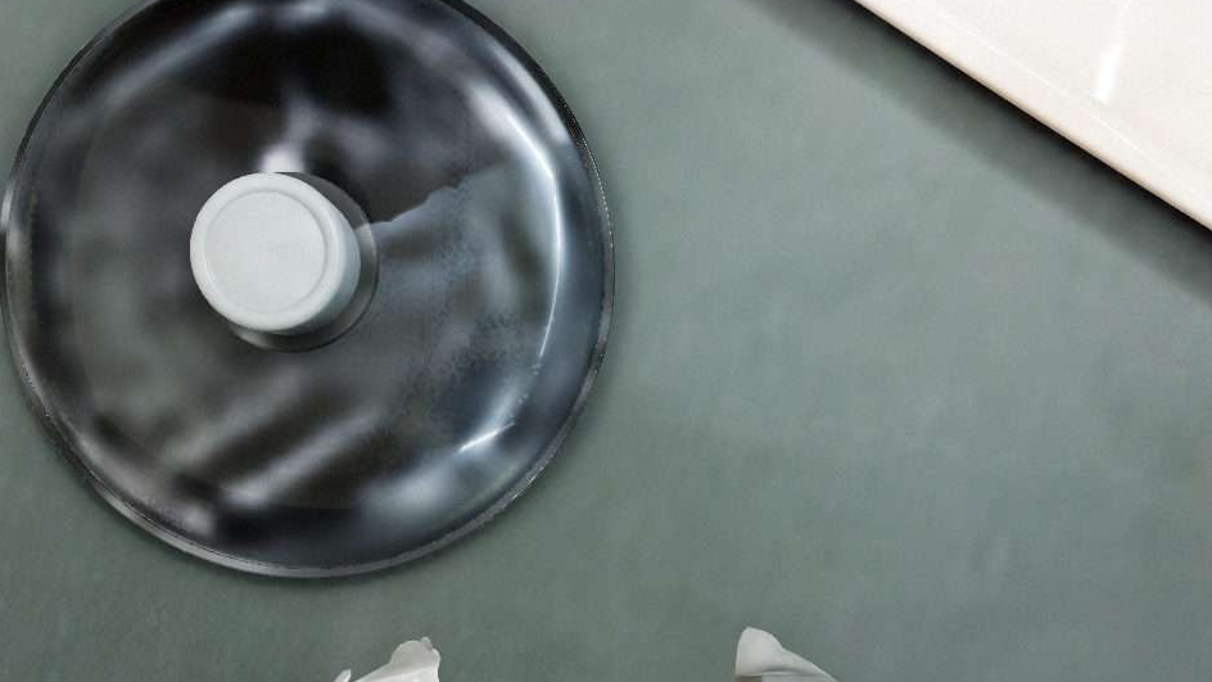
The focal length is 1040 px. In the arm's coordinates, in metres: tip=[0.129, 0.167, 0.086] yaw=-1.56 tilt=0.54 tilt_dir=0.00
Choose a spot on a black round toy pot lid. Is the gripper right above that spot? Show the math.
Black round toy pot lid: at (320, 170)
Spot straight below the gripper: (588, 586)
Offset right in the picture ~ -0.048 m
Offset up in the picture ~ 0.078 m
Picture right, in the arm's axes = (cos(yaw), sin(yaw)) = (cos(-1.56), sin(-1.56)) = (0.011, -1.000)
Picture up, in the arm's axes = (-sin(yaw), cos(yaw)) = (1.000, 0.011)
Move = offset right * picture right + offset up * picture up = -0.048 * (0.011, -1.000) + 0.078 * (1.000, 0.011) = (0.077, 0.049) m
Target = tip + move = (0.129, 0.167) + (0.077, 0.049) = (0.206, 0.216) m
Distance to move = sqrt(0.077**2 + 0.049**2) = 0.091 m
Lined up (within 0.02 m)? 0.091 >= 0.02, so no
